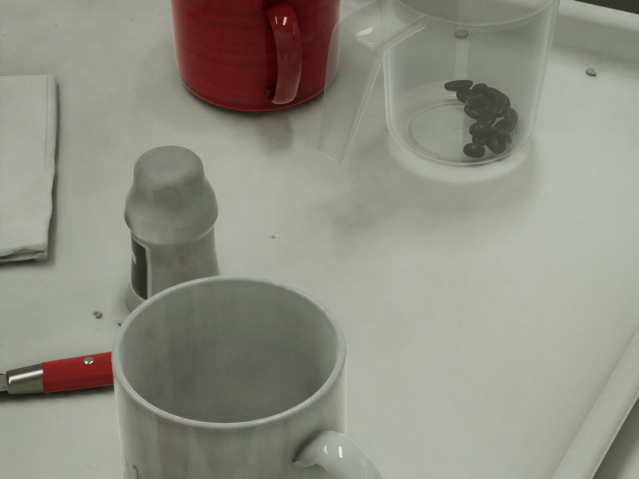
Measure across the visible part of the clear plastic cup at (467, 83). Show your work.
True size ≈ 10.2 cm
Edge pixels: (325, 81), (544, 85)
Size in pixels = √((544 - 325)² + (85 - 81)²) = 219 px
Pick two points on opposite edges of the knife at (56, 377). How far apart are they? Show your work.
True size ≈ 1.3 cm
Edge pixels: (54, 360), (58, 391)
Size in pixels = √((58 - 54)² + (391 - 360)²) = 31 px
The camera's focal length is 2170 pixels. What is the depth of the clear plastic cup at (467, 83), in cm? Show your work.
Depth = focal length × true size / size in pixels = 2170 × 10.2 / 219 = 101.1 cm
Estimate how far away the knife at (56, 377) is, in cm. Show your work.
Depth = focal length × true size / size in pixels = 2170 × 1.3 / 31 = 91.0 cm
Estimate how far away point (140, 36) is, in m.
1.08
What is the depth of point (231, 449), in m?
0.72
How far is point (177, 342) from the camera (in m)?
0.79
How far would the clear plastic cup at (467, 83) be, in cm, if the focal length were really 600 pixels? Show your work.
Depth = focal length × true size / size in pixels = 600 × 10.2 / 219 = 27.9 cm
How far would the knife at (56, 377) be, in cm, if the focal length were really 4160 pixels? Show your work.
Depth = focal length × true size / size in pixels = 4160 × 1.3 / 31 = 174.5 cm
